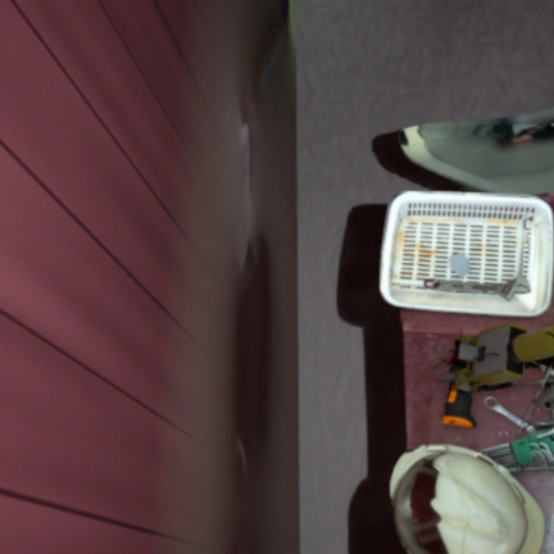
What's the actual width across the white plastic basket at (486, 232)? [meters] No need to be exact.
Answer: Edge to edge, the white plastic basket at (486, 232) spans about 0.3 m.
